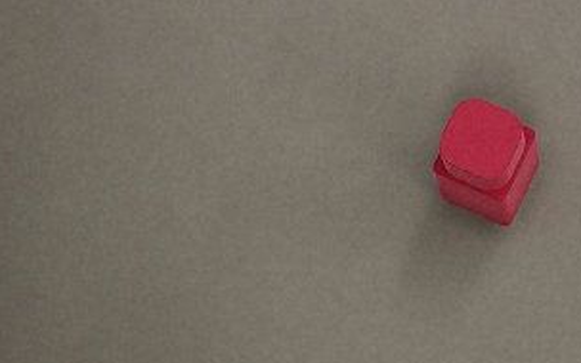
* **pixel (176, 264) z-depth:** 67.2 cm
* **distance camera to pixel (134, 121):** 69.1 cm
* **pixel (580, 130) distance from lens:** 65.8 cm
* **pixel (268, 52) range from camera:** 68.9 cm
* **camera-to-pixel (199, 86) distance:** 69.0 cm
